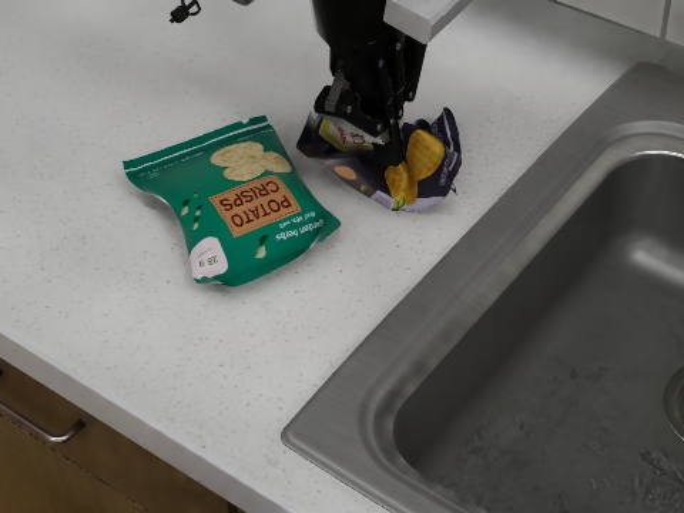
**Question:** What's the depth to point (42,375)?
**Answer:** 41.5 inches

**Question:** What is the depth value of point (56,131)?
**Answer:** 48.4 inches

**Question:** Please report the distance between the lens and point (361,365).
**Answer:** 39.8 inches

